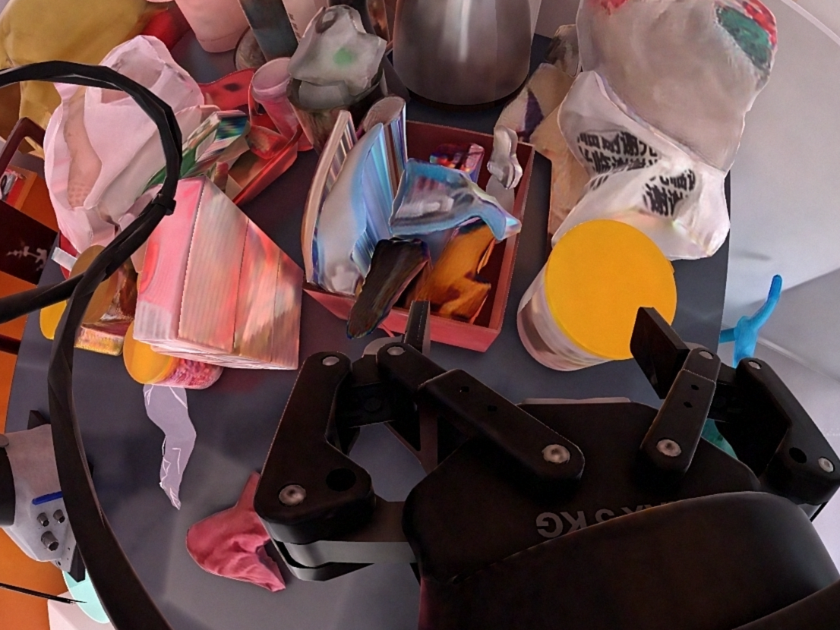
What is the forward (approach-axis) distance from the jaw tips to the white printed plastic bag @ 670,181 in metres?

0.171 meters

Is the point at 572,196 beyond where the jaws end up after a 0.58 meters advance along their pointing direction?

no

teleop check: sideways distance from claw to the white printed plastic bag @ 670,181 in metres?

0.152 meters right

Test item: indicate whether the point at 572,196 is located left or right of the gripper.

right

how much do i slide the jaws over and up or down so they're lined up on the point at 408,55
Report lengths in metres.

0.092 meters left and 0.170 meters up

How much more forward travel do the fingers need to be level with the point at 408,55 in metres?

0.317 meters

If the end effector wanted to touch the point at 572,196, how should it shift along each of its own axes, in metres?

0.084 meters right, 0.013 meters up and 0.253 meters forward

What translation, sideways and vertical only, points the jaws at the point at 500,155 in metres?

0.002 meters left and 0.057 meters up

